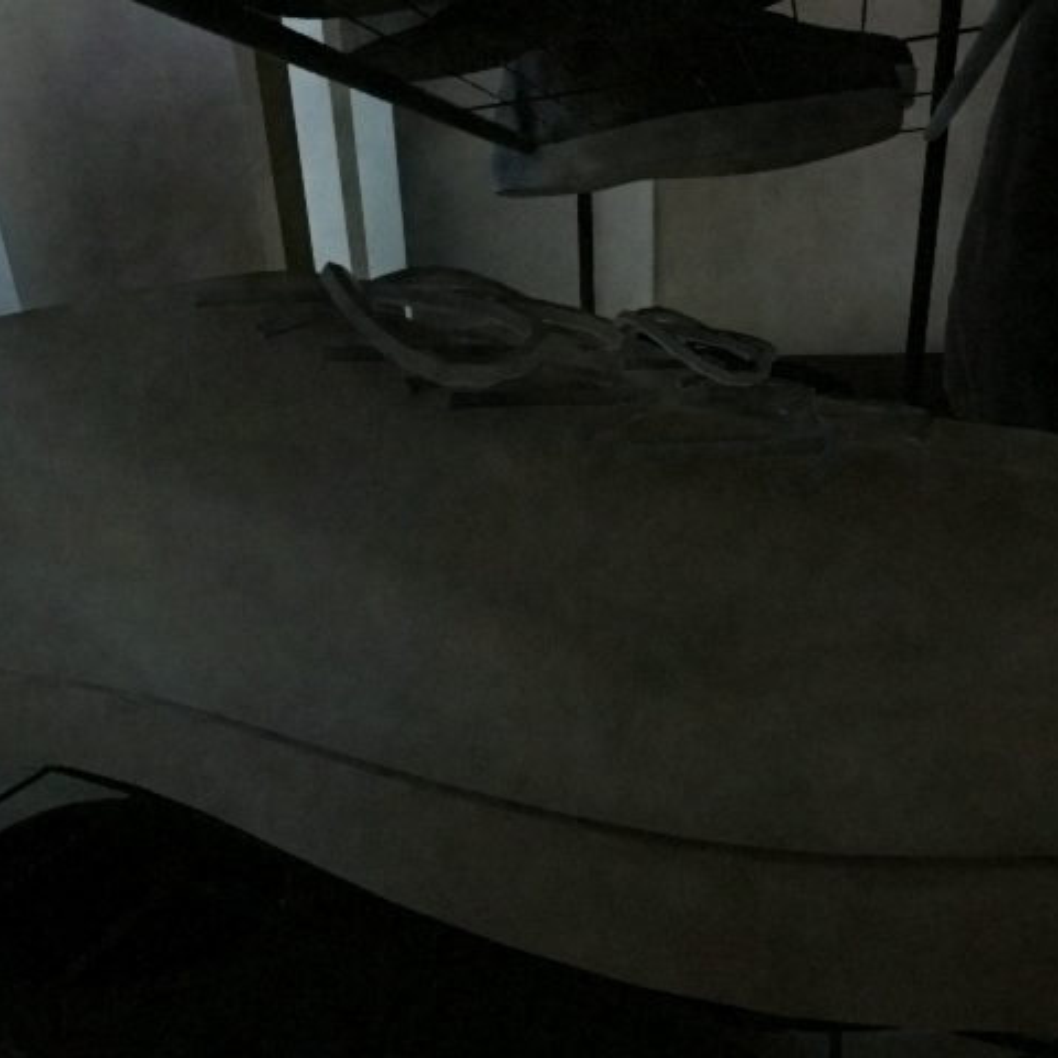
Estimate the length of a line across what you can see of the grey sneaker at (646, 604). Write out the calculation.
Physical size: about 8.1 cm
Edge pixels: (537, 954), (710, 401)
Size in pixels = sqrt((710 - 537)^2 + (954 - 401)^2) = 579 px
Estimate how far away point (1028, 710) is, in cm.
7.0
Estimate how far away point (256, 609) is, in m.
0.102
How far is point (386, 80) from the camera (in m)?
0.350
